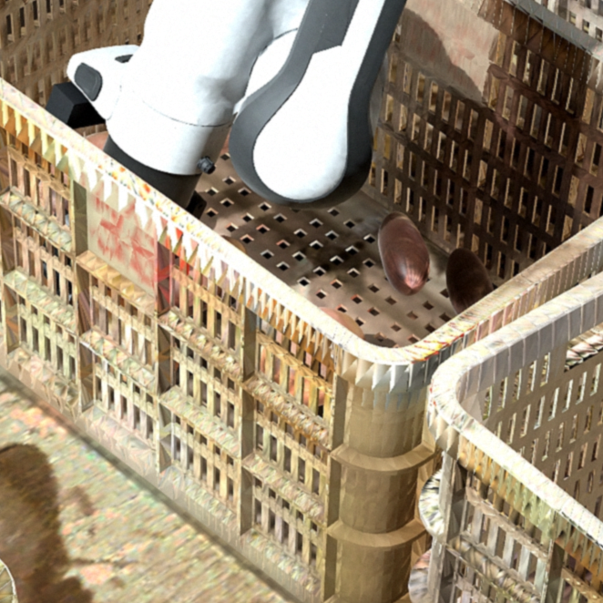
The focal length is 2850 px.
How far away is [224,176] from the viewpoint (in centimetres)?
235.5

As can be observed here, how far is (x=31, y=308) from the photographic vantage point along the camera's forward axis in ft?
7.064

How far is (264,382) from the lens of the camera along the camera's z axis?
1956mm

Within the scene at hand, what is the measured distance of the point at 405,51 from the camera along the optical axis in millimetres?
2218

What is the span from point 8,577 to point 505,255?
0.691 m

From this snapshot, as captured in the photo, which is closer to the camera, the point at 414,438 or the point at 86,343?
the point at 414,438

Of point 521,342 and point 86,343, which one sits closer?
point 521,342

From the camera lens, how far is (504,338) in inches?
72.42

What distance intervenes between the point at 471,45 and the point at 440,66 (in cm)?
4.5

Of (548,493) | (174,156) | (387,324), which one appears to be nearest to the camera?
(548,493)

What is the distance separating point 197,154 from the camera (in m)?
2.070

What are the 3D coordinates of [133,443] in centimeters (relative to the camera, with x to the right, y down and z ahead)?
(-12.6, 10.6, 213.1)

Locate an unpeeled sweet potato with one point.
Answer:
(407, 259)

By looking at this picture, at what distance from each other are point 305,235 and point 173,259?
359 millimetres

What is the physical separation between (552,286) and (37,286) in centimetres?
42.7

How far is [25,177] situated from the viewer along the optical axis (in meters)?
2.060

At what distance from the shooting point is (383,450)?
1905 millimetres

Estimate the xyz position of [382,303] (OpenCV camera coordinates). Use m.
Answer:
(0.064, 0.002, 2.258)
